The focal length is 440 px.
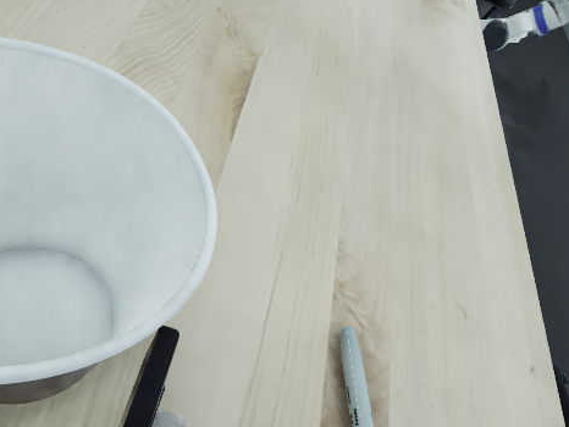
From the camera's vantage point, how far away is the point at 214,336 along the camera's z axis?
0.215 m

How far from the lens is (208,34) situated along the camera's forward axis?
0.331 meters

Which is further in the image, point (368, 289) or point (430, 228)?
point (430, 228)

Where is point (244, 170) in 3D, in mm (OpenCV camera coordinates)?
(-24, -27, 279)

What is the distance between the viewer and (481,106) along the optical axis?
19.04 inches

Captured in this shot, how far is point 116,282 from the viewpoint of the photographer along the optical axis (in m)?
0.186

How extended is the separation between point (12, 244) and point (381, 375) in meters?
0.194

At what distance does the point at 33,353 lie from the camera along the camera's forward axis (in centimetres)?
17.1

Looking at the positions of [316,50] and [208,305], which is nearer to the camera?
[208,305]

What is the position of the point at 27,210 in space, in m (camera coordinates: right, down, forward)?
(-0.096, -0.001, 0.171)

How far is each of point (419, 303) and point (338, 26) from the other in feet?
0.920

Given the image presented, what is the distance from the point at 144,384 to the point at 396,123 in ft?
1.052

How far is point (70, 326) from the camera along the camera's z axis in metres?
0.181

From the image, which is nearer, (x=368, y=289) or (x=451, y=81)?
(x=368, y=289)

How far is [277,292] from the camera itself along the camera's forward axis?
0.799 feet

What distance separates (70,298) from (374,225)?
19.6 cm

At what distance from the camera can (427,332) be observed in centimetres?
27.7
